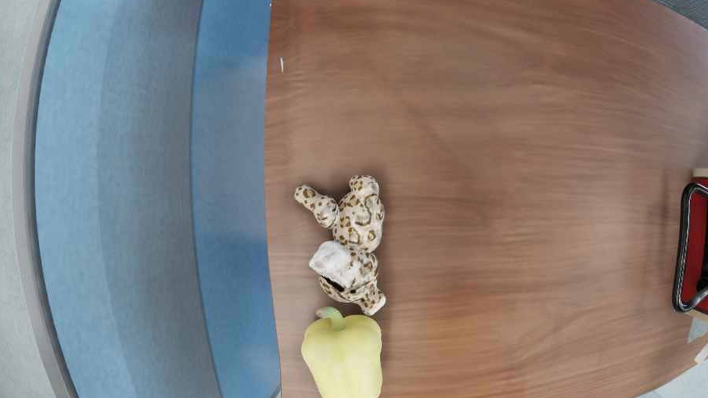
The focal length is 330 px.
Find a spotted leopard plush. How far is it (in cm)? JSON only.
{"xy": [339, 265], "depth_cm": 16.5}
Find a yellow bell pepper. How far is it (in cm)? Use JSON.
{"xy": [329, 341], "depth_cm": 16.2}
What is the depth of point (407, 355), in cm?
20.1
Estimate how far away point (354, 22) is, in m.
0.189
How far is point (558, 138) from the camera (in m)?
0.192
